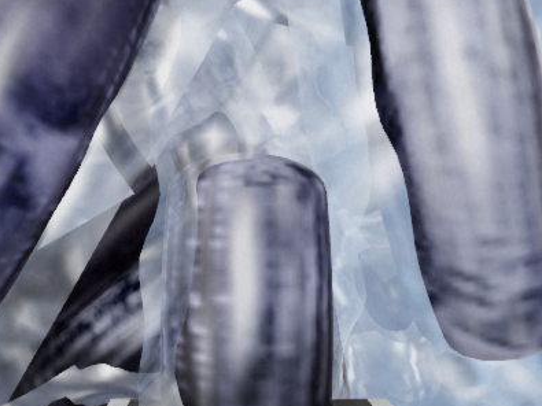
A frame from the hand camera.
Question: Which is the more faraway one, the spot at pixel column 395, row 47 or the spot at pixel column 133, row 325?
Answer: The spot at pixel column 133, row 325

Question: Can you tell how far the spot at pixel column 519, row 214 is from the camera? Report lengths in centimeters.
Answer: ~11.5 cm

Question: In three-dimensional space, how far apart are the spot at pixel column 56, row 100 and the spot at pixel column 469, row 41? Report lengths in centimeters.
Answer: ~9.7 cm

